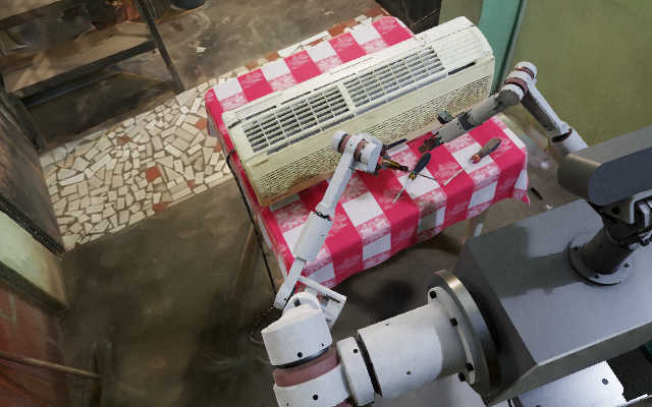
- Which has the lower depth value, the yellow handled screwdriver seen at column 389, row 164 or the spot at pixel column 4, row 196?
(A) the yellow handled screwdriver seen at column 389, row 164 (B) the spot at pixel column 4, row 196
- (A) the yellow handled screwdriver seen at column 389, row 164
- I'd like to know which is nearer the camera: the brownish-grey handled screwdriver seen at column 475, row 158 or the spot at pixel column 336, row 387.
(A) the brownish-grey handled screwdriver seen at column 475, row 158 (B) the spot at pixel column 336, row 387
- (B) the spot at pixel column 336, row 387
- What is the depth value of the spot at pixel column 464, row 402?
(A) 10ft (B) 5ft
- (B) 5ft
